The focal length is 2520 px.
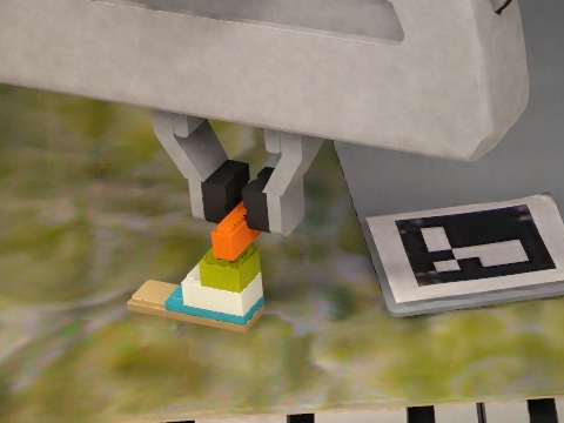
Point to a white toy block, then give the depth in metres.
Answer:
(232,300), 0.882 metres

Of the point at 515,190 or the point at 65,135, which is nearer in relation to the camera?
the point at 515,190

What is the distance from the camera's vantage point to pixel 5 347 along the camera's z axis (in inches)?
35.06

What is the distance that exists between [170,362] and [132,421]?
3.7 centimetres

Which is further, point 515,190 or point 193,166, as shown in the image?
point 515,190

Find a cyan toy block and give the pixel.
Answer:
(175,301)

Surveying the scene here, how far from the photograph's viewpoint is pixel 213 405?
84.7 centimetres

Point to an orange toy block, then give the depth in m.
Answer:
(229, 232), 0.858 m

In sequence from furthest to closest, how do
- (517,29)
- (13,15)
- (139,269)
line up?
(139,269) > (13,15) > (517,29)

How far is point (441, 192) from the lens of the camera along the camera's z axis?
0.963 meters

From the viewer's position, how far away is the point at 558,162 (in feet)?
3.206

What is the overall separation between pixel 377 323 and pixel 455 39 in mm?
142

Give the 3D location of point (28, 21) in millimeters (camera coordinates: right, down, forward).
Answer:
(-86, -64, 855)

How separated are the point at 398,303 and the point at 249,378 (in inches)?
2.58

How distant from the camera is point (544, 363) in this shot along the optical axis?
0.854 meters

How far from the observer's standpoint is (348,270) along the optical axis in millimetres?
919

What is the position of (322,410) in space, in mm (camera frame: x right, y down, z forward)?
(14, 66, 840)

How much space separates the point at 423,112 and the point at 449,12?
3.8 cm

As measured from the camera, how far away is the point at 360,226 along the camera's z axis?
946 mm

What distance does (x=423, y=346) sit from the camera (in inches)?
34.25
